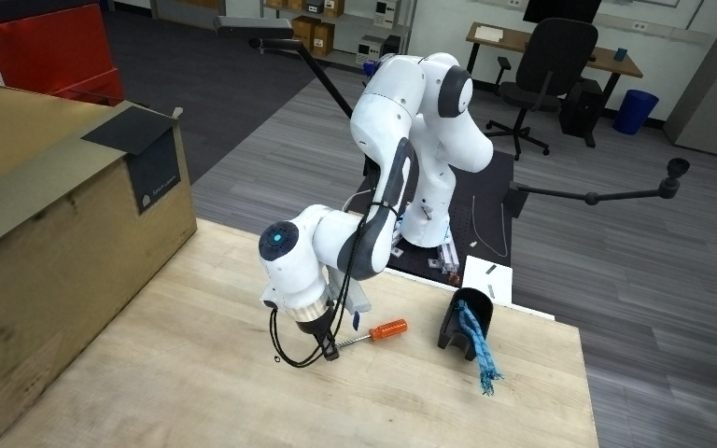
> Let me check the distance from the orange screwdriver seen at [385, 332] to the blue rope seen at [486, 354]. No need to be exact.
Estimated: 22 cm.
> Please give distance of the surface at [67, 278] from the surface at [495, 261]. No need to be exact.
About 118 cm apart.
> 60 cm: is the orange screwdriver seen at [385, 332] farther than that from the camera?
yes
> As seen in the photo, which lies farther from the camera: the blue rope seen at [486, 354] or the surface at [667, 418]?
The surface at [667, 418] sits farther back.
